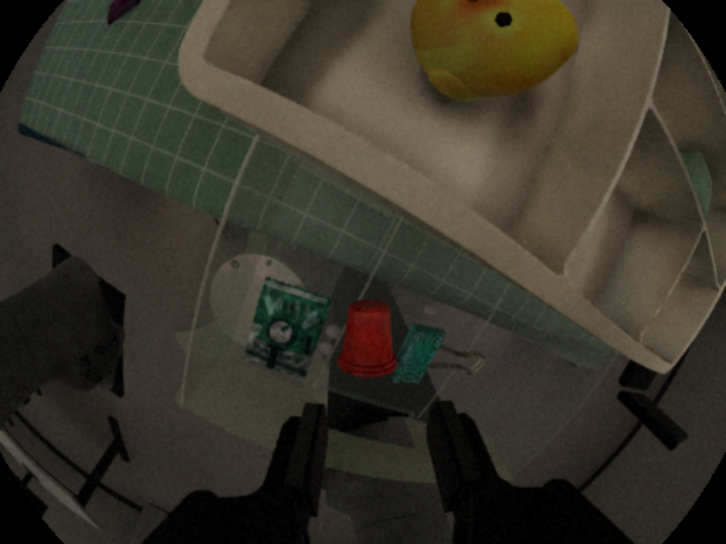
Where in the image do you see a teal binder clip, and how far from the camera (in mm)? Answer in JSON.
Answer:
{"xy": [407, 357], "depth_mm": 143}

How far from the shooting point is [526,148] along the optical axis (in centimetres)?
6.8

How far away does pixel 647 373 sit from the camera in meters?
0.761

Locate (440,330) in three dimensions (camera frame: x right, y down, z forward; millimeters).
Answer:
(43, 32, 147)

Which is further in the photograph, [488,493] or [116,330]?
[116,330]

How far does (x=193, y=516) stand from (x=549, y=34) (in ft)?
0.417

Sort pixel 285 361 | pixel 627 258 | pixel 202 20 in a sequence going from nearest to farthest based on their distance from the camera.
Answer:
pixel 202 20 → pixel 627 258 → pixel 285 361

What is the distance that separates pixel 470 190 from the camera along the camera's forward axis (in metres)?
0.071

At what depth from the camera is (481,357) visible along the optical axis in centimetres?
15.7

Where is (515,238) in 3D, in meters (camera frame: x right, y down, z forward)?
(0.043, -0.009, 0.070)

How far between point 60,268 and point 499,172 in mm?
457

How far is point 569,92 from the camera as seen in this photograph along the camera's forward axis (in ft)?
0.198

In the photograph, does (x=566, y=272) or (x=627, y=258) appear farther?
(x=627, y=258)

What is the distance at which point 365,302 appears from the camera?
0.134m

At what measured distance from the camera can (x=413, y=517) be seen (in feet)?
0.659

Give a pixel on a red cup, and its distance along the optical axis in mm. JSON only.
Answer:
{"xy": [382, 360], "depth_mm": 125}

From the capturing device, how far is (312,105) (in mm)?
62

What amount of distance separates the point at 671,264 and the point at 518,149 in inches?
2.86

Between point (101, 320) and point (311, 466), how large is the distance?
0.365 meters
